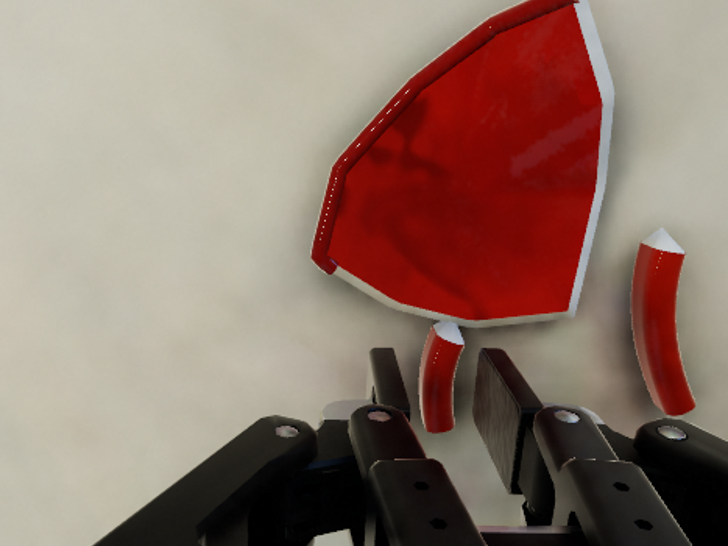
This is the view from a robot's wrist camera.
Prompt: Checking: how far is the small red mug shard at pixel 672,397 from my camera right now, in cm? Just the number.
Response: 18

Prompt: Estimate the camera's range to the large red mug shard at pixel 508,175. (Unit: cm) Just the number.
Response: 17

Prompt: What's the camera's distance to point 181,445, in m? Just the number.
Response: 0.19

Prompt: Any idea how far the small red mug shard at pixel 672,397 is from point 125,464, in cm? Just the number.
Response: 17

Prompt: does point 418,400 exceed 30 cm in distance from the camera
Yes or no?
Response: No.

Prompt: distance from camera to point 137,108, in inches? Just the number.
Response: 7

